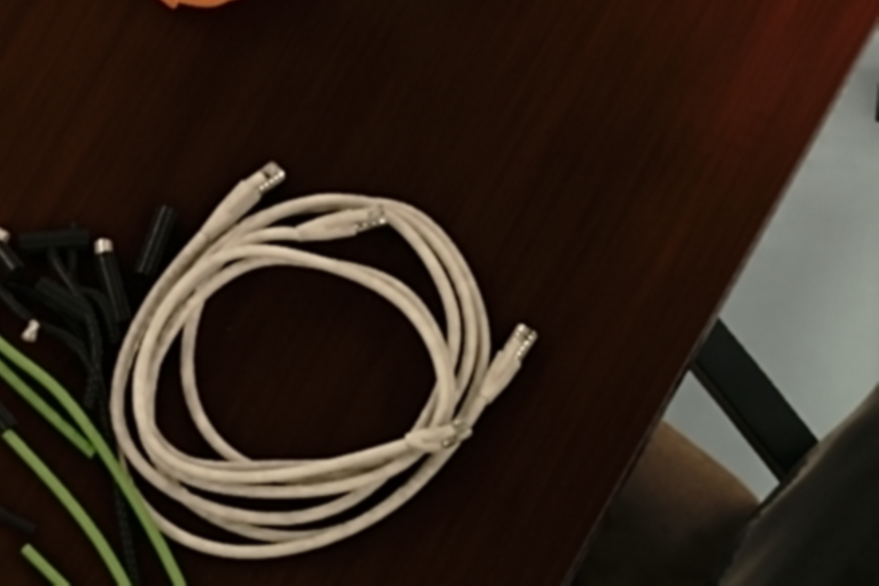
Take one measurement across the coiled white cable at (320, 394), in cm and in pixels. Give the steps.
True size ≈ 18.3 cm
Edge pixels: (167, 269), (426, 482)
Size in the image = √((426 - 167)² + (482 - 269)²) = 335 px
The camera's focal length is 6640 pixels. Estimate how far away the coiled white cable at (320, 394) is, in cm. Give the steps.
Depth = focal length · true size / size in the image = 6640 · 18.3 / 335 = 362.7 cm
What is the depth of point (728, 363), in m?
3.733
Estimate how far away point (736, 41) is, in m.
3.635
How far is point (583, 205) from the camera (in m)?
3.603
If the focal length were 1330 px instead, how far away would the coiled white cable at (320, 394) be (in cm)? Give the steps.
Depth = focal length · true size / size in the image = 1330 · 18.3 / 335 = 72.7 cm
